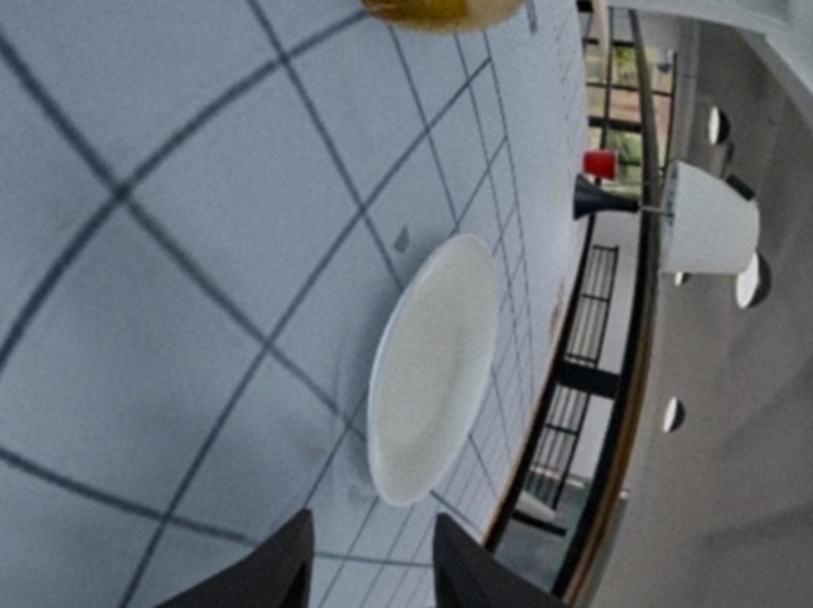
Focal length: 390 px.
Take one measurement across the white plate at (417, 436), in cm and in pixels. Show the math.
Real span ≈ 14.8 cm
Edges: (397, 505), (465, 233)
Apparent span = √((465 − 397)² + (505 − 233)²) = 280 px
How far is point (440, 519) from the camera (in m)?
0.10
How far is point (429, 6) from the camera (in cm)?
10.6
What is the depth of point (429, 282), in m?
0.20
